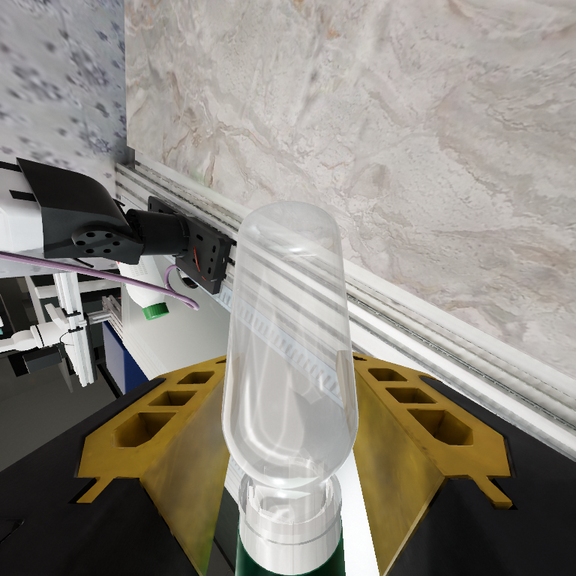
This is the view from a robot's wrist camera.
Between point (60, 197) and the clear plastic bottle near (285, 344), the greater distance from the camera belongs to point (60, 197).
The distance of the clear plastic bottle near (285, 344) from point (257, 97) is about 28.2 centimetres.
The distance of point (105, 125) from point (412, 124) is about 57.7 centimetres.
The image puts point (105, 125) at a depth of 37.3 centimetres.
